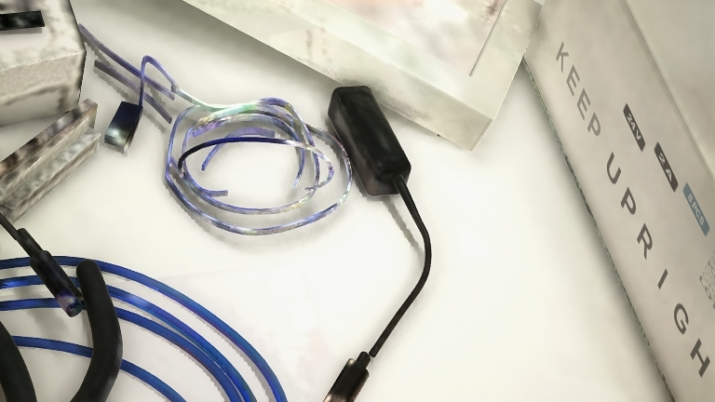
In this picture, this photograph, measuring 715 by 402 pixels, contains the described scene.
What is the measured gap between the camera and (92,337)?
3.036ft

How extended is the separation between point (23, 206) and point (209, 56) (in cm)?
16.4

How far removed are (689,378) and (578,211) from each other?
133mm

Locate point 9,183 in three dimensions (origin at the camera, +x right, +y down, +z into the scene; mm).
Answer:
(-168, -8, 962)

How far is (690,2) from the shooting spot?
1023 mm

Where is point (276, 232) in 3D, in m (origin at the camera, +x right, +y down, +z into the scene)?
(-0.040, 0.016, 0.991)

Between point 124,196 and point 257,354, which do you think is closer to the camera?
point 257,354

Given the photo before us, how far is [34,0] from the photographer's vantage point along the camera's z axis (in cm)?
102.5

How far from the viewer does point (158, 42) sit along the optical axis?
1087 mm

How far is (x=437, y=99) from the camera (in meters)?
1.06

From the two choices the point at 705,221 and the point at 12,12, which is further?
the point at 12,12

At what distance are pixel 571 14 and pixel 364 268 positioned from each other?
0.19m

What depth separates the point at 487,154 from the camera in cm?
108.1

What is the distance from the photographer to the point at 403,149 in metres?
1.07

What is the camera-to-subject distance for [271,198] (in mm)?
1024

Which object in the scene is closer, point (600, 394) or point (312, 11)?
point (600, 394)

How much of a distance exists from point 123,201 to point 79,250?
0.136 ft
